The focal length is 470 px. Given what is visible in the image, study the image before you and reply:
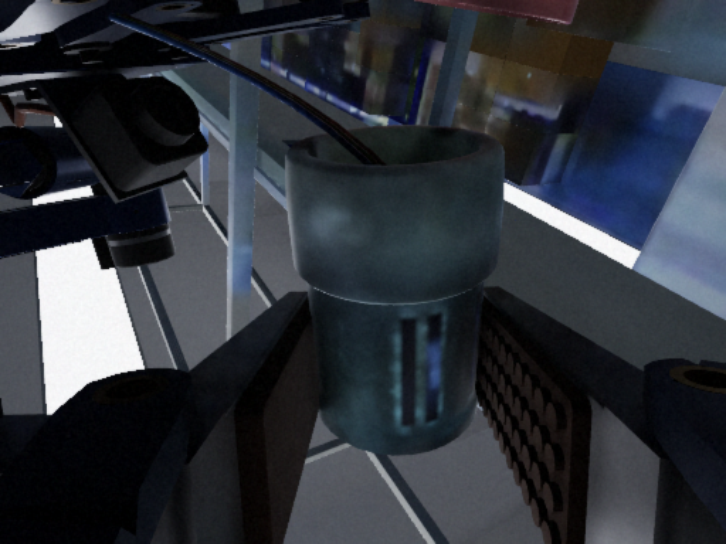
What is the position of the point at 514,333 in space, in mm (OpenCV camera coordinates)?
(23, 9, 70)

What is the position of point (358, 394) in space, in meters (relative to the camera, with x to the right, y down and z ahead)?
(-0.001, 0.021, 0.081)

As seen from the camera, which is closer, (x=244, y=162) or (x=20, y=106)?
(x=20, y=106)

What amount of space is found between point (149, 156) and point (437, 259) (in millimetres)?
89

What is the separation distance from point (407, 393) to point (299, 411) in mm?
19

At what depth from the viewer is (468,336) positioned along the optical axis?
80 mm

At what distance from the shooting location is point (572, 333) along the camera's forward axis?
0.07 m

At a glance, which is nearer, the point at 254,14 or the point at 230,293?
the point at 254,14

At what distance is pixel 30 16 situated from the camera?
71 mm

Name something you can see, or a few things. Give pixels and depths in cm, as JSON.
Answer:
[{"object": "white rack post", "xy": [237, 152], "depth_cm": 84.7}]

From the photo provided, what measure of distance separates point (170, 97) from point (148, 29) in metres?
0.06

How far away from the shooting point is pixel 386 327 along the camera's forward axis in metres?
0.07

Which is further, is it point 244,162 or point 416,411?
point 244,162

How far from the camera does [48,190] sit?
0.40 meters

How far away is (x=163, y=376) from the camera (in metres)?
0.04

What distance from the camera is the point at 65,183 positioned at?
416mm

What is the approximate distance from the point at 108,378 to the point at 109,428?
0.035 ft

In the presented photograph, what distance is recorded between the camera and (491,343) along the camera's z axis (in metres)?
0.08
